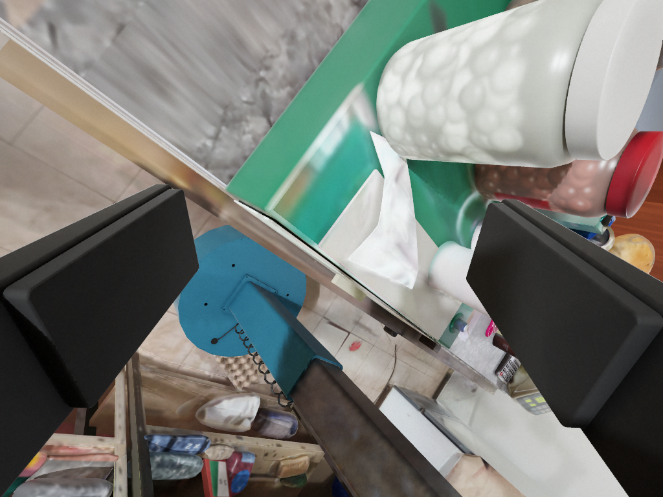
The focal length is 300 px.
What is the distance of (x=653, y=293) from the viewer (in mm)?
38

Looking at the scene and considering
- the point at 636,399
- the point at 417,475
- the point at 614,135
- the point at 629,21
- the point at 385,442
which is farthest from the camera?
the point at 385,442

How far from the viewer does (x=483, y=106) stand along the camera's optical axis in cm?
17.8

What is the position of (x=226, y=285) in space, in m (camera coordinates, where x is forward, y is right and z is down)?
(1.209, -0.427, 0.148)

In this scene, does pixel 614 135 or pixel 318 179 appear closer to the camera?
pixel 614 135

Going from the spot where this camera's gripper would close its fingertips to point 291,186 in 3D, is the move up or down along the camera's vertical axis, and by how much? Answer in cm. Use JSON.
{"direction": "up", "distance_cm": 4.4}

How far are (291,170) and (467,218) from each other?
0.25m

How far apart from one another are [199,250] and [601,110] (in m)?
1.25

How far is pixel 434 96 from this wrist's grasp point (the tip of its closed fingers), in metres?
0.17

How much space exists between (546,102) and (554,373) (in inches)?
6.37

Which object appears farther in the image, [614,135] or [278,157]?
[278,157]

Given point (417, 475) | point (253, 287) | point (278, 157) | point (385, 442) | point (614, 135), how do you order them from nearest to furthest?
point (614, 135) < point (278, 157) < point (417, 475) < point (385, 442) < point (253, 287)

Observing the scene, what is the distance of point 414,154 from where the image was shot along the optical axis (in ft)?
0.83

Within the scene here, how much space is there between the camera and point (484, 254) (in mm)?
72

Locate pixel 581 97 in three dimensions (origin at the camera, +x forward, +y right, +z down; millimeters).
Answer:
(145, 122, -74)

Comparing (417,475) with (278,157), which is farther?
(417,475)

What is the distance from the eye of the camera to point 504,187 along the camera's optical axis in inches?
12.91

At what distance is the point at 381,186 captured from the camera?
27.3cm

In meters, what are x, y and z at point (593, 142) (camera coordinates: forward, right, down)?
(0.155, 0.136, -0.055)

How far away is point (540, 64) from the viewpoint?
0.15 metres

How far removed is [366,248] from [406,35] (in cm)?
18.0

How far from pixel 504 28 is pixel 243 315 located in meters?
1.12

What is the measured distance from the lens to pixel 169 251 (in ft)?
0.22

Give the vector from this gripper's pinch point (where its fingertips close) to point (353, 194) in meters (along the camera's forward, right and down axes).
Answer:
(0.186, 0.019, -0.045)

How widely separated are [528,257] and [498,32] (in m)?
0.18

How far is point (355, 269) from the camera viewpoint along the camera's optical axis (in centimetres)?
28.7

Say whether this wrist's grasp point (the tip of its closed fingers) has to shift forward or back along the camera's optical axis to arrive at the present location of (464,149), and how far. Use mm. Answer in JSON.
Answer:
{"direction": "forward", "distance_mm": 132}
